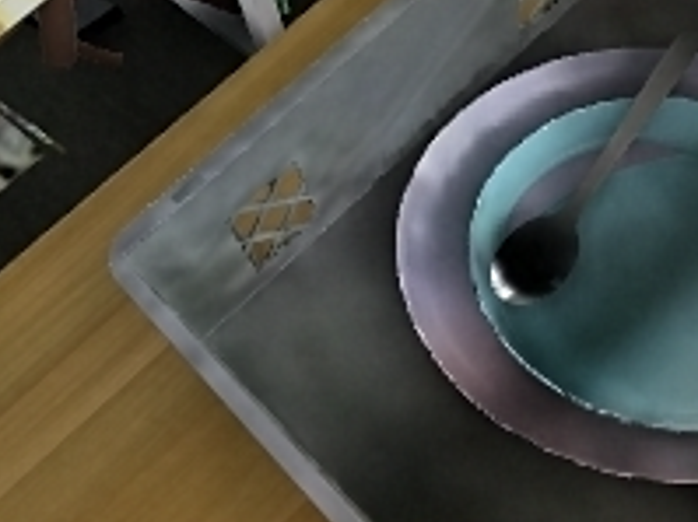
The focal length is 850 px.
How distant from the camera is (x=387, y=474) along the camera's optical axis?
1.475ft

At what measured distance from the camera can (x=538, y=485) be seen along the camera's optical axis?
1.438 ft

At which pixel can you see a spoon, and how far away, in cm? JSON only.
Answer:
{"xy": [555, 246], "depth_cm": 48.3}

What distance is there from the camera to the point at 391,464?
1.482 feet

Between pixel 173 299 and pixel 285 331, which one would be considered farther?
pixel 285 331

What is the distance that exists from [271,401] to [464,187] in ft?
0.552

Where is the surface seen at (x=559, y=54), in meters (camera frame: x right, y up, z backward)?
(0.129, 0.130, -0.549)

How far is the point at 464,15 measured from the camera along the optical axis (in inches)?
18.75

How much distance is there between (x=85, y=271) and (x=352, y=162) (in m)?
0.187

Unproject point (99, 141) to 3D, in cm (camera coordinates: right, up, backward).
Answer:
(-46.9, 22.3, -153.4)

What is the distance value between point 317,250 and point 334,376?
0.262 ft

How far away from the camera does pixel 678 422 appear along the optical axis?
1.410 ft

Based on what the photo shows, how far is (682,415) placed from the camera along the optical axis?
1.422ft

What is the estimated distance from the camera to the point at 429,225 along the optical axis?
49.8 cm

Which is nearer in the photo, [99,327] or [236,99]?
[99,327]

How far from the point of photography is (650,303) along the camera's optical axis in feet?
1.520

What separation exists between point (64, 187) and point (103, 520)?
3.752 ft
